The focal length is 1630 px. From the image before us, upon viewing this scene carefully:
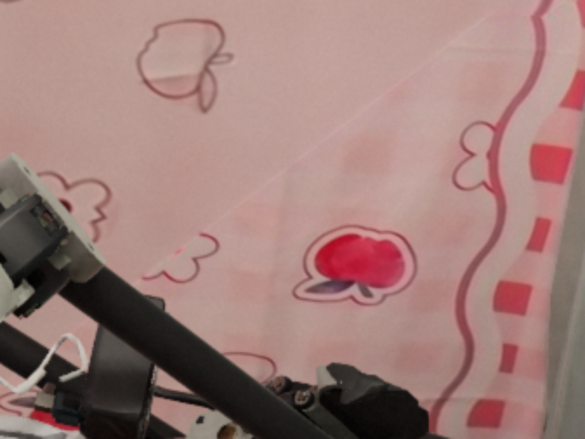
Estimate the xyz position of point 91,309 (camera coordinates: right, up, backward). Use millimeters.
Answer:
(-86, -39, -692)

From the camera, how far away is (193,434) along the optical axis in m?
0.840

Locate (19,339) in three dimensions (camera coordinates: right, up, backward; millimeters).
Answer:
(-155, -68, -922)

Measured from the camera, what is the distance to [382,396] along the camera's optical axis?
2.594 ft

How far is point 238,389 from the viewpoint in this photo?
0.742 metres

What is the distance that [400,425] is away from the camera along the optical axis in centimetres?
81.0

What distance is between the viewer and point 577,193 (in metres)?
1.036

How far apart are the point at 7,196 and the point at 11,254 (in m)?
0.050

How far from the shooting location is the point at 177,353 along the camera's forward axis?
71.8cm

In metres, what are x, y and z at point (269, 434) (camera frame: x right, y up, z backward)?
(-0.011, -0.100, -0.761)

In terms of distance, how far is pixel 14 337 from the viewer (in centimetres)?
92.0

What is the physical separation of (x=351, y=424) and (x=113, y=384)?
13.5cm

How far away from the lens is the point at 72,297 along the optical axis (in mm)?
686

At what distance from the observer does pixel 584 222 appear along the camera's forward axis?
1.053m
